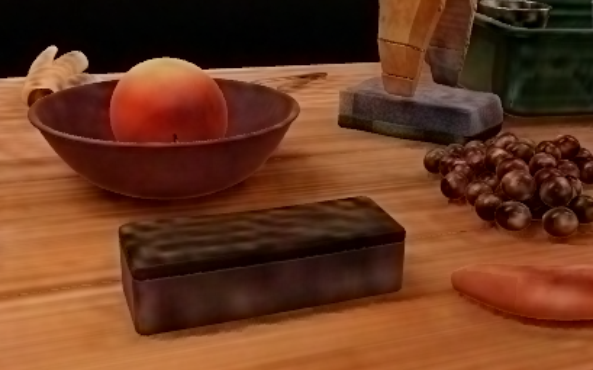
| the dark purple grapes at (495, 186) distance from lens (cm) | 49 |
| more distant: the purple bowl at (154, 164) or the black eraser block at (208, 270) | purple bowl |
| farther from viewpoint the point at (571, 234) vs the point at (154, 273) | point at (571, 234) |
| the black eraser block at (208, 270) → the point at (60, 126) length (cm) | 23 |
| the point at (137, 89) depth (cm) | 49 |
| direct distance the dark purple grapes at (495, 186)–the purple bowl at (154, 164) (cm) | 20 |
